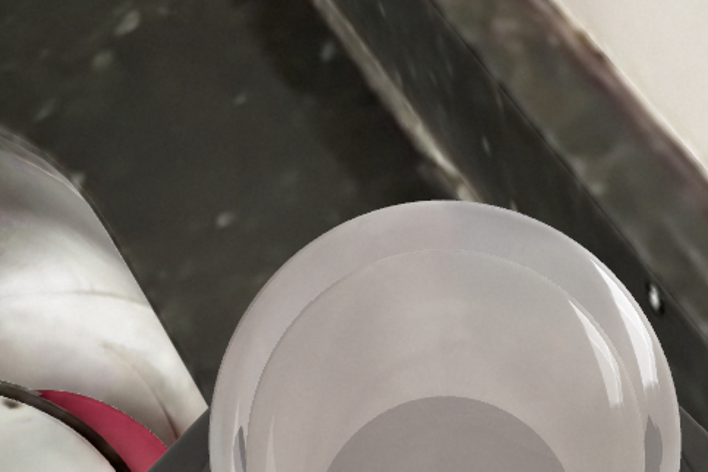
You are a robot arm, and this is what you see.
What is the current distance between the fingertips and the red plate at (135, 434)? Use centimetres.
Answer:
31.4 cm
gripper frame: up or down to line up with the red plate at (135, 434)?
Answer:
down
